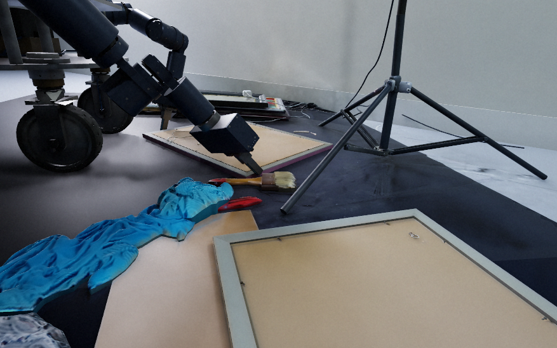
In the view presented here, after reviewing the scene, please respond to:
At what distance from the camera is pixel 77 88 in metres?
1.987

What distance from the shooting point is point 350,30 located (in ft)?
4.567

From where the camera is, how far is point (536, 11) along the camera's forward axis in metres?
1.028

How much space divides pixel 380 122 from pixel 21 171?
1298 millimetres

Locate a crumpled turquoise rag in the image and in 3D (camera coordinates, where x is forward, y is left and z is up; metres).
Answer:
[197, 207], at (0.574, 0.145, -0.060)

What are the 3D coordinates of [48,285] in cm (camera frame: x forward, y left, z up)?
(40.7, 28.8, -14.0)

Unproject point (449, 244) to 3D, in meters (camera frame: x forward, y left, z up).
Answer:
(0.522, -0.295, -0.121)

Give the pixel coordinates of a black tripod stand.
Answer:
[394, 85]

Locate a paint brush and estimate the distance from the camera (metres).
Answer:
(282, 180), 0.716 metres

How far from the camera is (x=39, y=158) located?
73.5 cm

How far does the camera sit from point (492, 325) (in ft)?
1.206

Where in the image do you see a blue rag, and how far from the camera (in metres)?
(106,260), 0.454 metres

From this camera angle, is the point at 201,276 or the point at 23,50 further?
the point at 23,50

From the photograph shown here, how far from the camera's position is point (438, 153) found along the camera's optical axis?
3.348 ft

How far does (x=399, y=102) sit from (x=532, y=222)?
2.813 feet

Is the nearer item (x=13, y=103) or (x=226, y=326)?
(x=226, y=326)

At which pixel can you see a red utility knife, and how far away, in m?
(229, 206), 0.624 m

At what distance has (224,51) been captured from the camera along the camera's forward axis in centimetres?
182.2

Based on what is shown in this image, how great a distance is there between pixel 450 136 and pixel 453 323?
1.075 meters

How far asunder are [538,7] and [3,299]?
1.566 meters

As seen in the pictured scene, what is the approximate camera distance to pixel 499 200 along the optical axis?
70.7 centimetres
